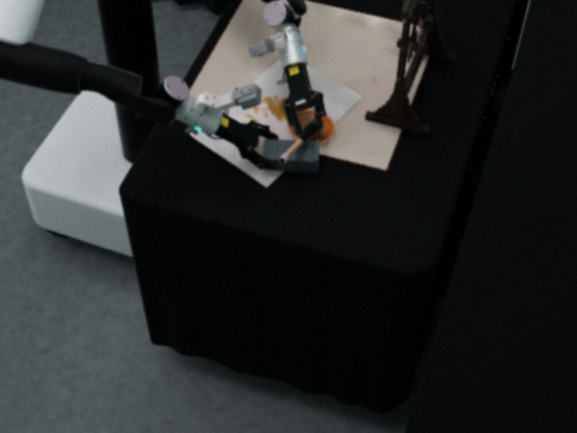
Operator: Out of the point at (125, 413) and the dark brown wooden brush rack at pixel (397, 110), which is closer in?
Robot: The dark brown wooden brush rack at pixel (397, 110).
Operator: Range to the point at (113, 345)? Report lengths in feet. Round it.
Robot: 8ft.
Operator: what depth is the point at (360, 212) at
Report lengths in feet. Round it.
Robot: 6ft.
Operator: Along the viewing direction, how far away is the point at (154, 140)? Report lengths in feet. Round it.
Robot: 7ft.
